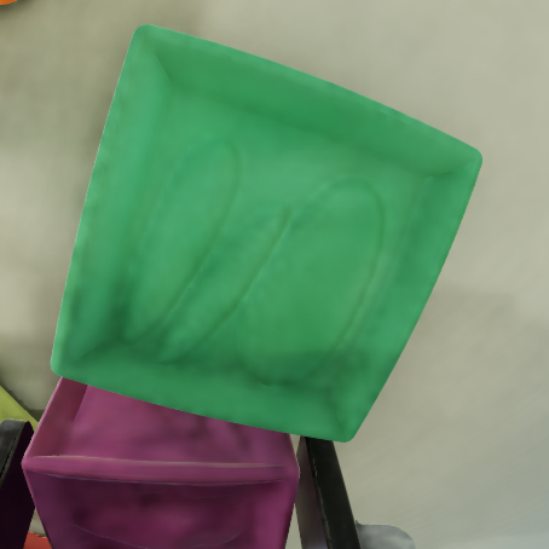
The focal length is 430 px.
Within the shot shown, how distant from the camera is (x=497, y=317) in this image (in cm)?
13.9

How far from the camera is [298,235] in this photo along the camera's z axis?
0.204ft

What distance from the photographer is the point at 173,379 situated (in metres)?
0.067

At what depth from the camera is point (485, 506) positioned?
0.594 feet

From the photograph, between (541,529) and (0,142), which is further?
(541,529)

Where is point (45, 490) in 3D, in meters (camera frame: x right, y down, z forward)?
(-0.045, 0.045, 0.072)

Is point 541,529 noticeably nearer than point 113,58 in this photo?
No

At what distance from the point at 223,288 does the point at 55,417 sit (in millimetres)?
54

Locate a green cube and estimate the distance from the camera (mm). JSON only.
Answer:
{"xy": [324, 218], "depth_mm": 62}

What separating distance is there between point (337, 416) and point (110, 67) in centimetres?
9.5

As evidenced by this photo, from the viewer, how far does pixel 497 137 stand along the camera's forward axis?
4.62 inches

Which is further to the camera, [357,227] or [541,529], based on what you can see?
[541,529]

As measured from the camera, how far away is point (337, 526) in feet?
0.252

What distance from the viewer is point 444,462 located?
16.1 centimetres

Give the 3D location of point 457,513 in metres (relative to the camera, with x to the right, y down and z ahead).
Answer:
(0.093, 0.115, 0.178)

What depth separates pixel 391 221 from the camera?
6.5 cm

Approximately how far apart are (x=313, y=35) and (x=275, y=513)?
0.113 metres
